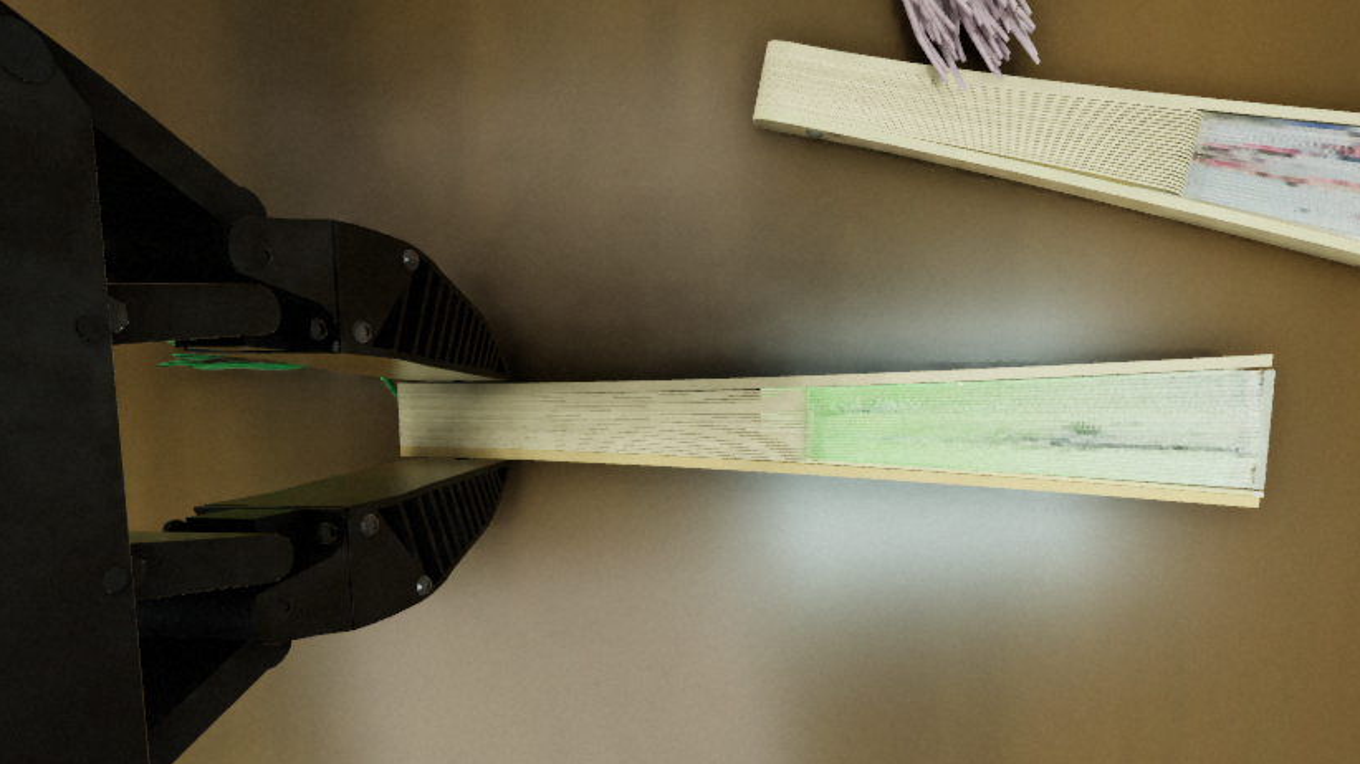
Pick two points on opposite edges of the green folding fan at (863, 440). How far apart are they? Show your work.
Actual size ≈ 20.8 cm
Endpoints: (400, 453), (1268, 430)
Size in the image = sqrt((1268 - 400)^2 + (453 - 430)^2) = 868 px
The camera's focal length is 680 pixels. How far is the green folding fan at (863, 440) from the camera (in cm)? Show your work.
Depth = focal length * actual size / size in the image = 680 * 20.8 / 868 = 16.3 cm
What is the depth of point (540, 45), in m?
0.179
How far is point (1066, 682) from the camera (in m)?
0.183
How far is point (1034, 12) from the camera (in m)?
0.168
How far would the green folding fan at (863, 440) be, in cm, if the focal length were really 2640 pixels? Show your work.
Depth = focal length * actual size / size in the image = 2640 * 20.8 / 868 = 63.3 cm
